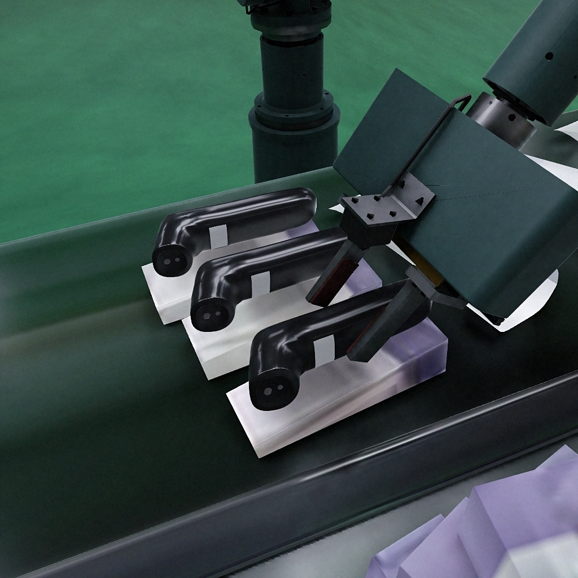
Would you say the spot at (178, 310) is behind the spot at (547, 511), depth-wise, from the camera's view?
Answer:
Yes.
Would you say the spot at (264, 136) is behind the spot at (328, 259), depth-wise, from the camera's view?
Answer:
Yes.
Would you say the spot at (384, 92) is behind the spot at (288, 245), depth-wise, from the camera's view?
Answer:
No.
What distance is there between the spot at (384, 92) and the spot at (264, 136) (millimeters)? Tell me briefly.
Answer:
Roughly 587 mm.
Depth reading at the spot at (527, 456) (millimeters)? Tell me briefly.
Answer:
Looks like 379 mm.
